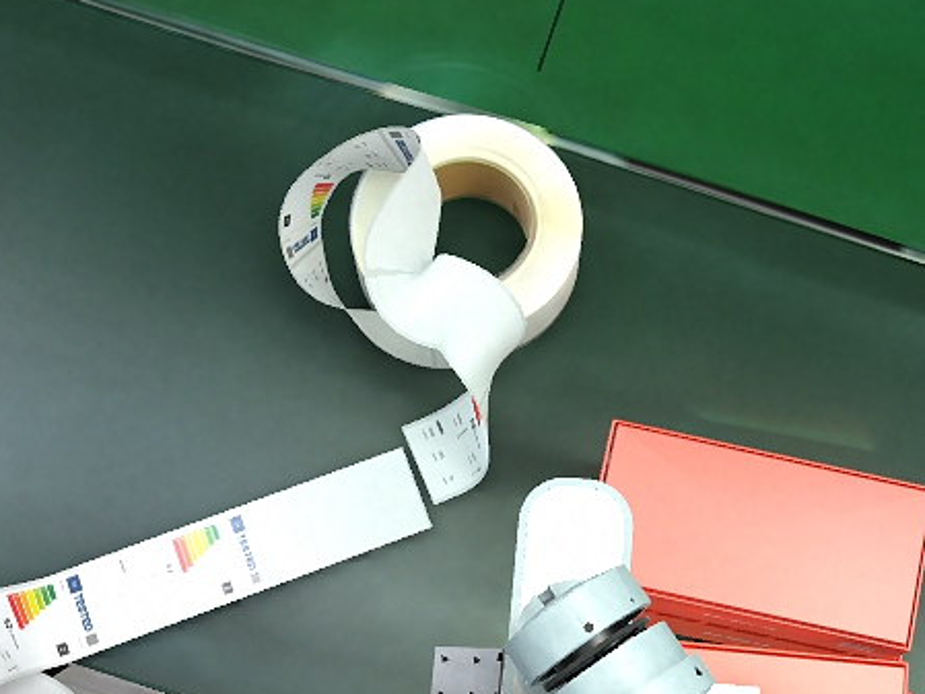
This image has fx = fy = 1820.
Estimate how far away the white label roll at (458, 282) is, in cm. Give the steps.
Actual size: about 15.1 cm
Edges: (369, 339), (580, 207)
Apparent size = sqrt((580 - 369)^2 + (339 - 207)^2) = 249 px
Distance = focal length * actual size / apparent size = 1820 * 15.1 / 249 = 110.4 cm
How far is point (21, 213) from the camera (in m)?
1.13
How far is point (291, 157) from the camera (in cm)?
115.0
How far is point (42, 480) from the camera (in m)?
1.08
